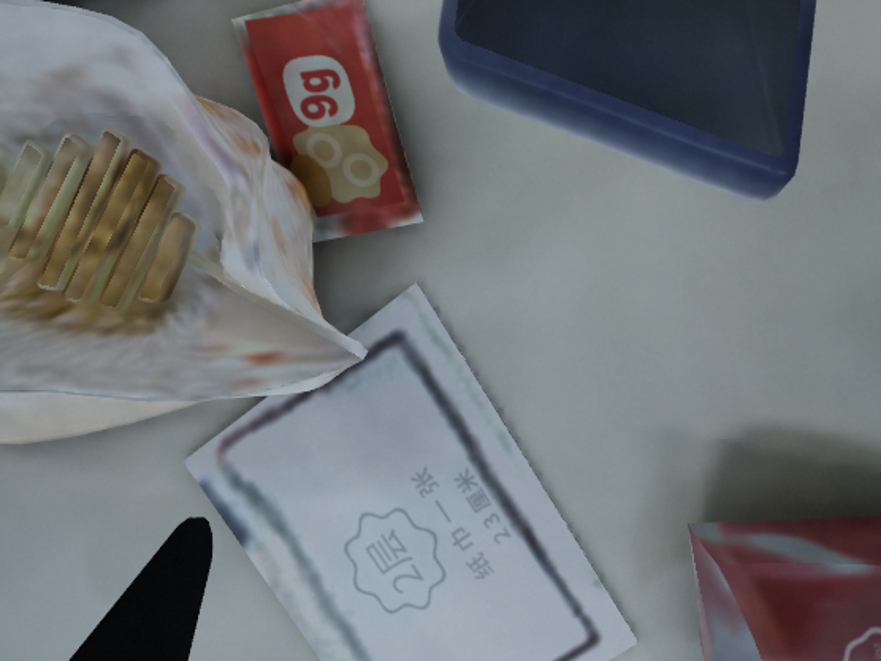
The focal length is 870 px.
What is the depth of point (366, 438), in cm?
34.6
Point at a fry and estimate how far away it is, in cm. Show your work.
Pixel: (54, 183)
Edges: (22, 262), (83, 136)
Apparent size = √((83 - 22)² + (262 - 136)²) = 140 px
Real size ≈ 4.7 cm
Distance = focal length · real size / apparent size = 870 · 4.7 / 140 = 29.2 cm
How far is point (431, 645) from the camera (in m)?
0.367
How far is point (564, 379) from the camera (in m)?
0.345
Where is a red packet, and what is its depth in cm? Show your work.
Pixel: (295, 87)
Edges: (295, 1), (359, 234)
Apparent size = √((359 - 295)² + (234 - 1)²) = 242 px
Real size ≈ 8.5 cm
Distance = focal length · real size / apparent size = 870 · 8.5 / 242 = 30.6 cm
